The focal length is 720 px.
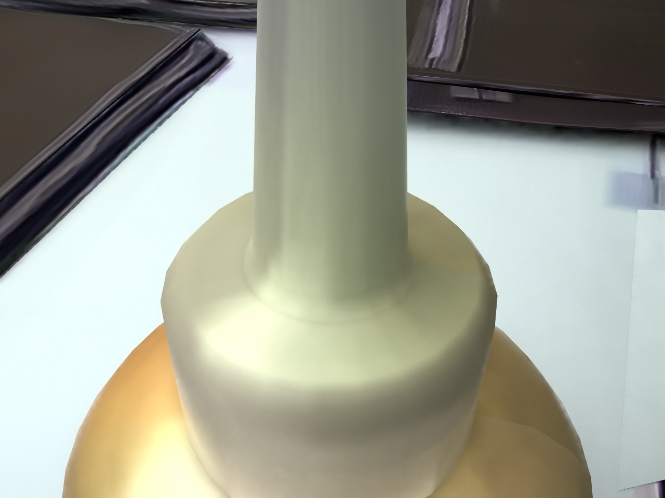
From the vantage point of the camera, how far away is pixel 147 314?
237 millimetres

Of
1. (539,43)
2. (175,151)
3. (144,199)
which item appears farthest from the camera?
(539,43)

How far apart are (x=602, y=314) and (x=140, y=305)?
0.500 ft

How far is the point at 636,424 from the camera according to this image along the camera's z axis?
205 mm

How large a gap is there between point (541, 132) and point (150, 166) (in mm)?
170

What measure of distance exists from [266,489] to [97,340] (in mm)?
179

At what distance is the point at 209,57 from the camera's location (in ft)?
1.194

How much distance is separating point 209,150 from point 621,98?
7.19 inches

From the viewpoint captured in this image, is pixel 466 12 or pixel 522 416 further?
pixel 466 12

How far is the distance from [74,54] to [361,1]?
340mm

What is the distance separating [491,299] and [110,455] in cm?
4.3

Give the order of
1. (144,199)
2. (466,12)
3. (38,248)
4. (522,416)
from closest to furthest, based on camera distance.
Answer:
(522,416), (38,248), (144,199), (466,12)

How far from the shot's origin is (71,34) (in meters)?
0.368

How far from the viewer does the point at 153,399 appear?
0.260 feet

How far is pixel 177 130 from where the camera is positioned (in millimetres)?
321

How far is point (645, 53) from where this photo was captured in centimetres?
35.5

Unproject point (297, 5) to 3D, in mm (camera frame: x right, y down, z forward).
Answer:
(-2, -15, 45)

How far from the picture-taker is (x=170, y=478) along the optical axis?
0.235 ft

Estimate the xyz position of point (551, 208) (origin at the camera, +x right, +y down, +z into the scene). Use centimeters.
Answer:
(8.5, -1.6, 28.0)

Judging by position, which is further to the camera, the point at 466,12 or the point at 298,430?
the point at 466,12

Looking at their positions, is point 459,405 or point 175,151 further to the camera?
point 175,151

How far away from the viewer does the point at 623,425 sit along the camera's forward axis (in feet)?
0.672

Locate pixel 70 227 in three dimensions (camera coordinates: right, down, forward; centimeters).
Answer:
(-9.8, -0.8, 27.0)
